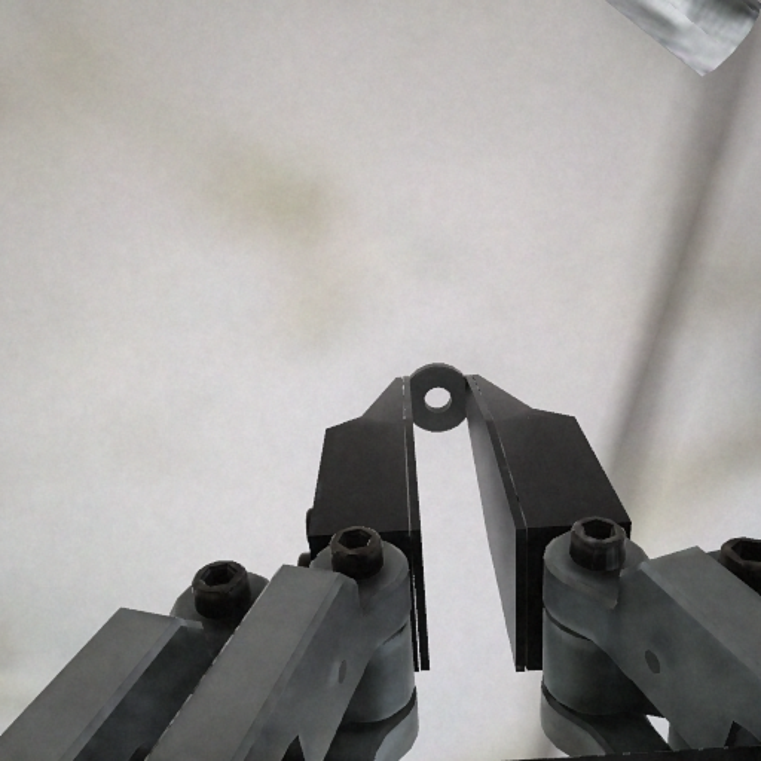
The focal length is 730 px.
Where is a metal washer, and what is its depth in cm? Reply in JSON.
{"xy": [448, 373], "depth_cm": 13.4}
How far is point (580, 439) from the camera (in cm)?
9.6
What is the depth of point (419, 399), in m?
0.136
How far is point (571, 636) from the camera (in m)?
0.071
